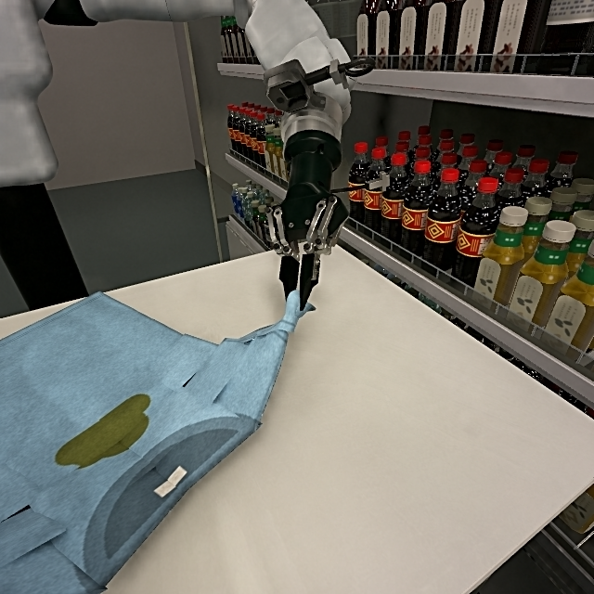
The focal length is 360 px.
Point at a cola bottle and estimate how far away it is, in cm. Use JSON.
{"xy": [437, 251], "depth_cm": 73.8}
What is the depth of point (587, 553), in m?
0.63
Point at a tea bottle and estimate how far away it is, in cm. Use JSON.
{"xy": [538, 305], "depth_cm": 57.4}
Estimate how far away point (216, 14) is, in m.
0.68
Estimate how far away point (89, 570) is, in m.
0.23
